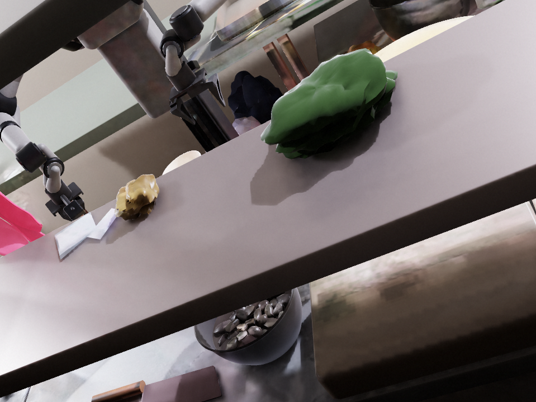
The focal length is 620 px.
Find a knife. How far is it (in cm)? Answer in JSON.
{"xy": [185, 391], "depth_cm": 112.7}
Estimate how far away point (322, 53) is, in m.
2.542
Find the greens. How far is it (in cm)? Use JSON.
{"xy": [342, 90], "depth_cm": 81.1}
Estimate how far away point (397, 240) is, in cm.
68.8
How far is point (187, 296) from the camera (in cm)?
79.7
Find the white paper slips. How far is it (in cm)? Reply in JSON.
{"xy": [65, 239], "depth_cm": 112.8}
